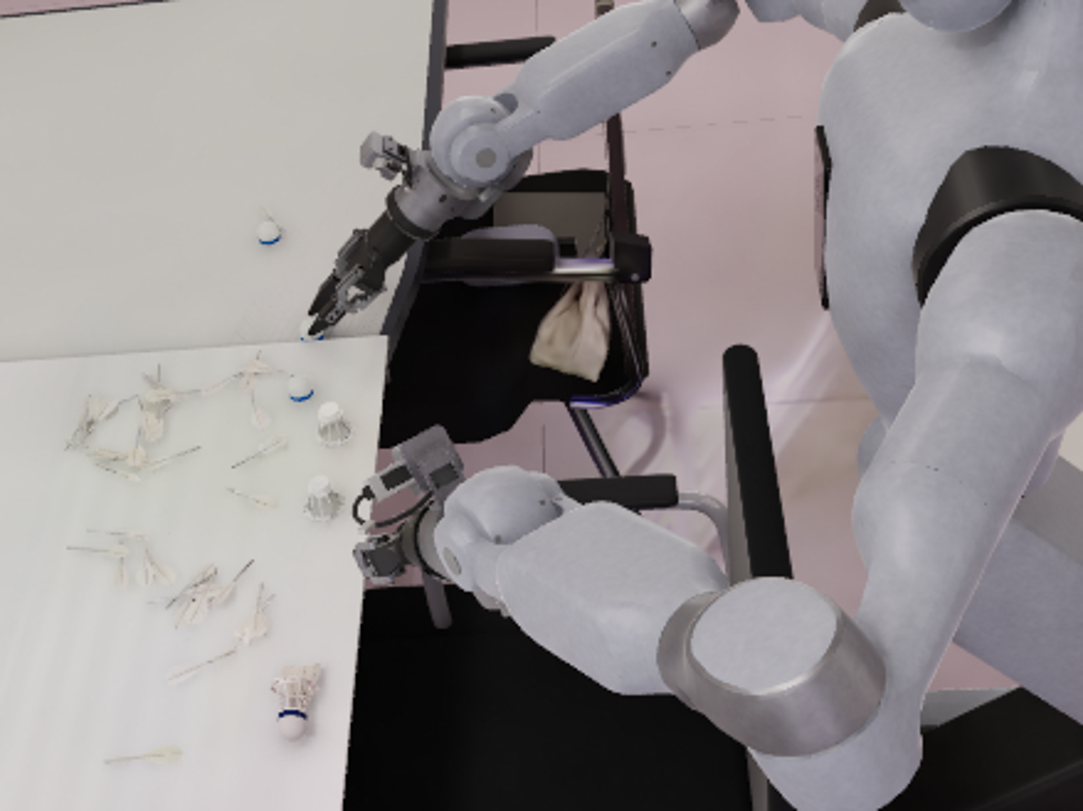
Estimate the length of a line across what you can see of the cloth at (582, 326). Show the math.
Physical size ≈ 8.9 cm
Opposite edges: (545, 316), (608, 334)
Size in the image = √((608 - 545)² + (334 - 316)²) = 66 px
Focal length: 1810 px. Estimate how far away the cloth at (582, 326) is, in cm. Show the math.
Distance = focal length × physical size / size in the image = 1810 × 8.9 / 66 = 244.1 cm
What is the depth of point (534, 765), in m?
1.89
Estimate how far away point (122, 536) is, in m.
1.86
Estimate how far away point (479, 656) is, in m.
2.02
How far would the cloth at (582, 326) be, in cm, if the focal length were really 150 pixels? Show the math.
Distance = focal length × physical size / size in the image = 150 × 8.9 / 66 = 20.2 cm
